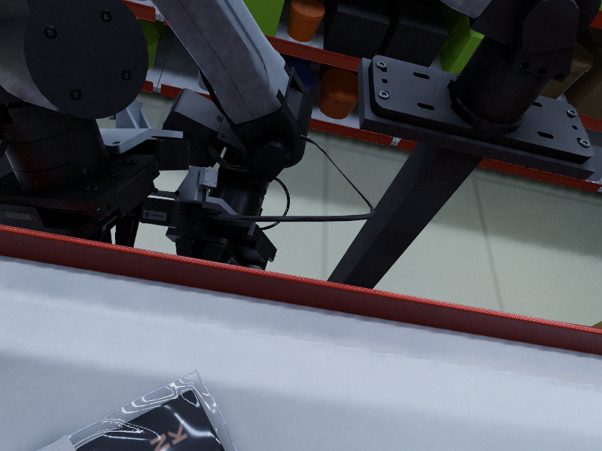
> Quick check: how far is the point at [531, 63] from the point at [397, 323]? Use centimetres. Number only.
20.5
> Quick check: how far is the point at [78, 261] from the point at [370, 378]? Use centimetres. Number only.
17.9
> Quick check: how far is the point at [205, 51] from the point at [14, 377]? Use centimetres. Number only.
27.8
